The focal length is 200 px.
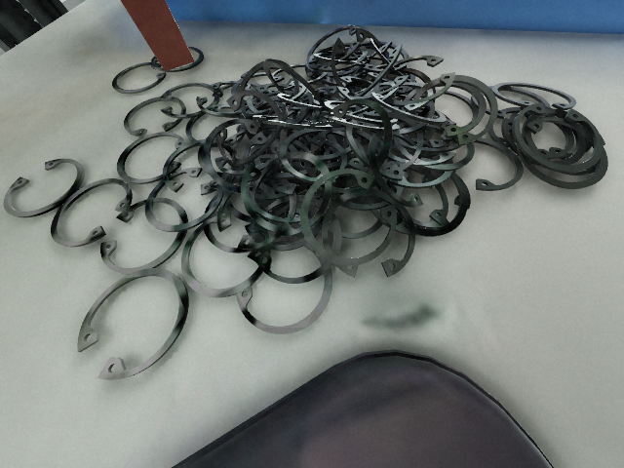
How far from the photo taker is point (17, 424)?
0.199ft

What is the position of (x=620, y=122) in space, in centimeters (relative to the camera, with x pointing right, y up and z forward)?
(15.3, 5.5, 10.1)

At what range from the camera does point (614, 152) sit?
0.305 feet

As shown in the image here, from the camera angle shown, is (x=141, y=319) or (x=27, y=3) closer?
(x=141, y=319)

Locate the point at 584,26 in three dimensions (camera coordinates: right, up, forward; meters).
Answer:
(0.176, 0.134, 0.131)

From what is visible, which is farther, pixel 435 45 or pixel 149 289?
pixel 435 45

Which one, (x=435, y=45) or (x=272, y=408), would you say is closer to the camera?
(x=272, y=408)

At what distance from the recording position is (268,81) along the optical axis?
13.1 centimetres

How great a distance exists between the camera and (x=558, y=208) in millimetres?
82

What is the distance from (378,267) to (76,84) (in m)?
0.23

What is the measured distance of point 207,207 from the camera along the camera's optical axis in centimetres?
8.9

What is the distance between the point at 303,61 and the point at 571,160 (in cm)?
15.5

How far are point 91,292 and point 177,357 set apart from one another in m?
0.04

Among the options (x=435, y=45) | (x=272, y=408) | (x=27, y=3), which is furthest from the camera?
(x=27, y=3)

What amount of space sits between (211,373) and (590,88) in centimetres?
23.0

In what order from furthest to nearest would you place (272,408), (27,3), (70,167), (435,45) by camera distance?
(27,3)
(435,45)
(70,167)
(272,408)

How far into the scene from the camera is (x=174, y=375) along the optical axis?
0.06m

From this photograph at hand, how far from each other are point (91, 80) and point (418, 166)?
8.71 inches

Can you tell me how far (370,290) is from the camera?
72 mm

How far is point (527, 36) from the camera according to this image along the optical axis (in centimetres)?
13.8

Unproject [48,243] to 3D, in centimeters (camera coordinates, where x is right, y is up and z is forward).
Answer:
(-11.3, -0.4, 8.7)

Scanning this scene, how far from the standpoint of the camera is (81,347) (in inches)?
2.58
